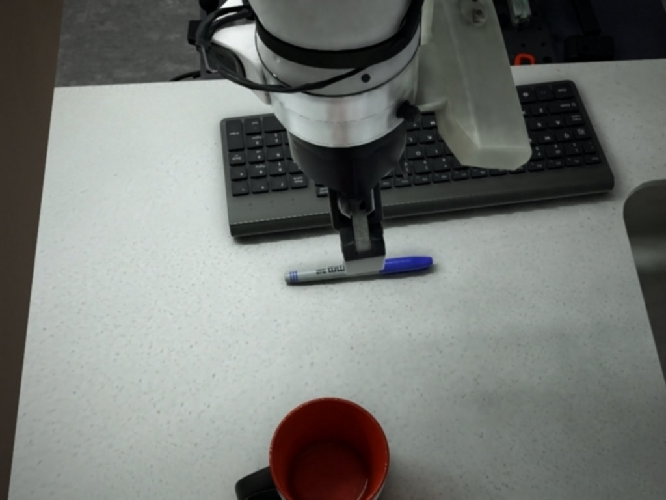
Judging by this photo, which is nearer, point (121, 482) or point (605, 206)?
point (121, 482)

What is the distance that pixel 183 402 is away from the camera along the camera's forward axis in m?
0.739

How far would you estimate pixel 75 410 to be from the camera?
73.5cm

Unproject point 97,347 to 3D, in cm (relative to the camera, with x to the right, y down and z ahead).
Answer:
(-20.7, 8.6, 76.2)

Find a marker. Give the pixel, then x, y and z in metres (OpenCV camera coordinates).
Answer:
(300, 275), at (-0.030, 0.023, 0.785)

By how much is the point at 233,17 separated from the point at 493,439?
0.419 m

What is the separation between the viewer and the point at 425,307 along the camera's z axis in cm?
78.2

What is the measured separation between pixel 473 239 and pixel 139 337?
0.320 meters

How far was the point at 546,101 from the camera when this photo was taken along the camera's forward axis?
0.878m

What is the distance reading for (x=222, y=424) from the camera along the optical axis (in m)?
0.730

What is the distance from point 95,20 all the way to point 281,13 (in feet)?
6.003

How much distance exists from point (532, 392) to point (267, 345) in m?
0.233

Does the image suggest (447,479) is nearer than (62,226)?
Yes

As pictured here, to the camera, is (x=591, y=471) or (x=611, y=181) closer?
(x=591, y=471)

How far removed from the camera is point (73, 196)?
0.836 metres

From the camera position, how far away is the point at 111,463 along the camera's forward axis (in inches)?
28.12

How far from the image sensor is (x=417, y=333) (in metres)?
0.770

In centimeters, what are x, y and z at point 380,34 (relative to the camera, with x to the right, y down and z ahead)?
(2.3, -10.4, 41.6)
